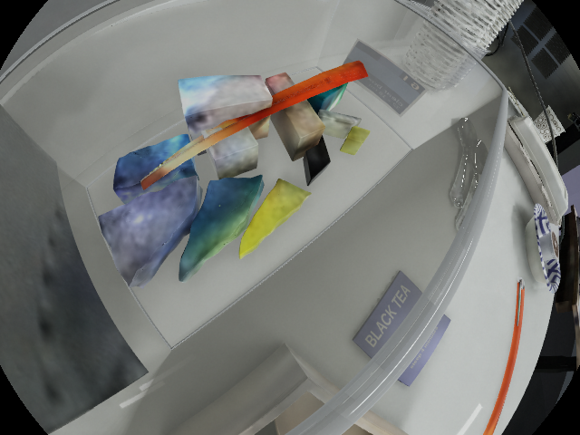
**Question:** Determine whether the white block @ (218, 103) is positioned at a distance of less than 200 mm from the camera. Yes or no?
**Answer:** Yes

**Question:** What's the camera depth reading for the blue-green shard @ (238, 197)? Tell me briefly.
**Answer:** Measured from the camera, the blue-green shard @ (238, 197) is 138 mm away.

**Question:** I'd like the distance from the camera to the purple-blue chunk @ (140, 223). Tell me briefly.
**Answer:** The z-distance from the camera to the purple-blue chunk @ (140, 223) is 116 mm.

